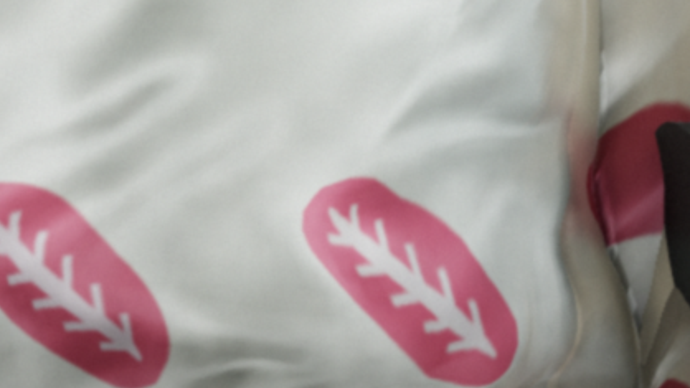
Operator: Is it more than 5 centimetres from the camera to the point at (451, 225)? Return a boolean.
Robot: true
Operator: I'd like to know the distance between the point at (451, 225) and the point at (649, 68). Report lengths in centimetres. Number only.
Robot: 2.7
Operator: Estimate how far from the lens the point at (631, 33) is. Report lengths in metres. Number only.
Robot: 0.098
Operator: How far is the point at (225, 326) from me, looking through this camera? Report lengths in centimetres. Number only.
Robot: 8.4
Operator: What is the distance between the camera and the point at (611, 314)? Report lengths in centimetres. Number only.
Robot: 9.3
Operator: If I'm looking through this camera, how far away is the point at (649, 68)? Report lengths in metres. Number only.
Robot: 0.097
